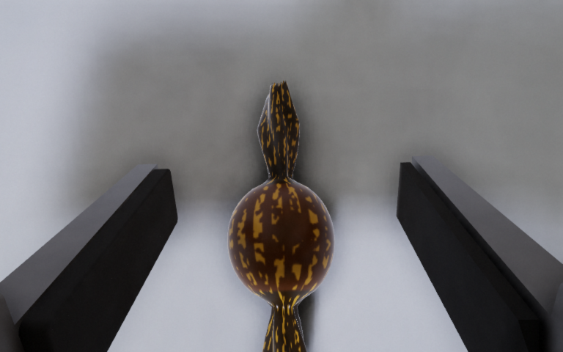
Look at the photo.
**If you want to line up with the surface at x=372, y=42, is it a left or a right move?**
Right.

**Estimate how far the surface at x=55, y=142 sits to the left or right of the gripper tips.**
0.067 m to the left.

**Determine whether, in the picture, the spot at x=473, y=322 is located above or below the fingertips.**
Below.

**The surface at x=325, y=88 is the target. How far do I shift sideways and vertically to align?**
0.012 m to the right, 0.014 m up.

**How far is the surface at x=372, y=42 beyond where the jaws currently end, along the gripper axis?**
0.052 m.

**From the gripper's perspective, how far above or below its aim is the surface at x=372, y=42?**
0.026 m up.

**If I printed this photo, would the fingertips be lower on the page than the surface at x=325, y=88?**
Yes.

